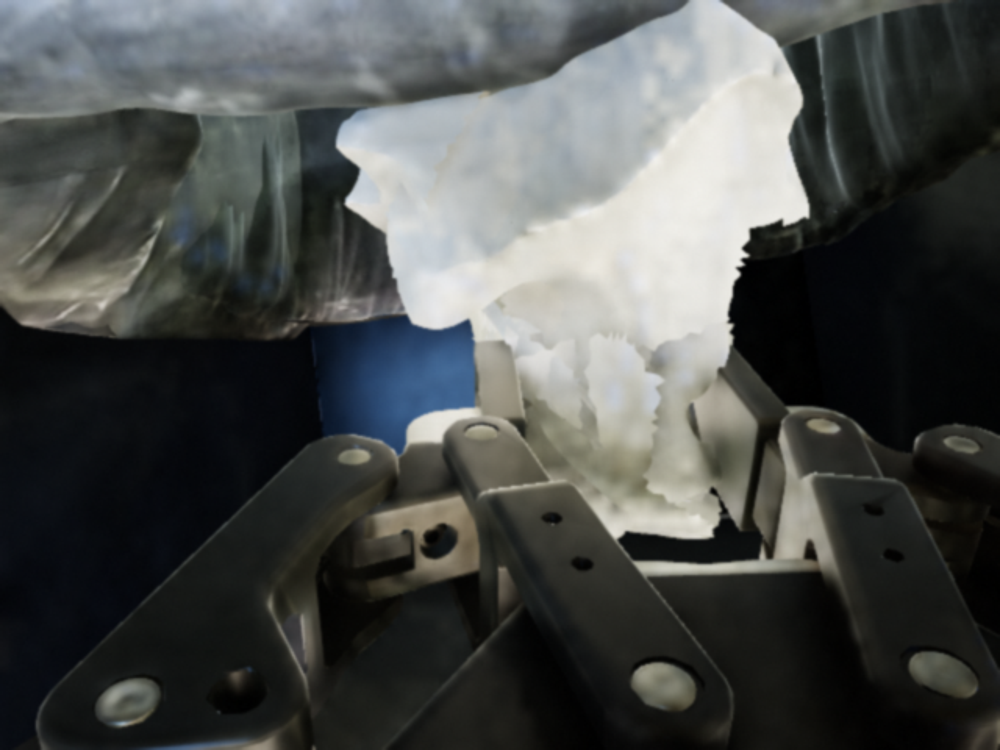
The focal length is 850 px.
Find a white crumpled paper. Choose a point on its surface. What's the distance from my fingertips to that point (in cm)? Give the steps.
Where the fingertips would meet: at (597, 382), depth ≈ 17.4 cm
White crumpled paper: at (624, 289), depth ≈ 14.6 cm
Forward = object depth − fingertip depth = 14.6 − 17.4 = -2.8 cm
Right of the fingertips ≈ 0.1 cm
Down from the fingertips ≈ -1.6 cm
Straight-line distance = √(forward² + right² + down²) = √((-2.8)² + 0.1² + (-1.6)²) = 3.2 cm
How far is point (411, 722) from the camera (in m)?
0.079
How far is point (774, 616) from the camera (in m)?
0.092
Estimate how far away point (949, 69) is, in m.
0.299
